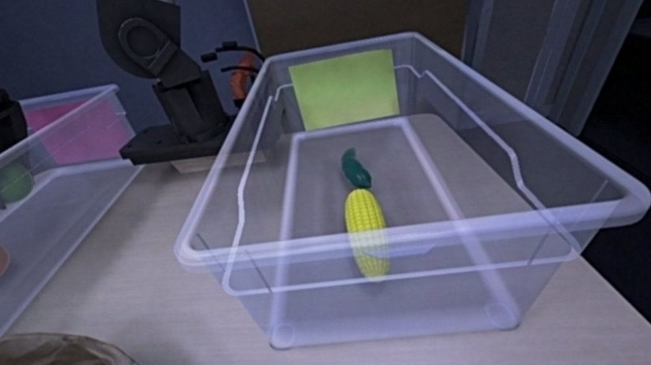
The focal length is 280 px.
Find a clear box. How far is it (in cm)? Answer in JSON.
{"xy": [284, 195], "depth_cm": 29.9}
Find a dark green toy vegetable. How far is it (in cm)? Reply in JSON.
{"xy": [356, 178], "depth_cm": 27.9}
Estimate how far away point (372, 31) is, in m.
1.257
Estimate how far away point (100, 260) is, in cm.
27.6
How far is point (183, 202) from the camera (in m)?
0.328
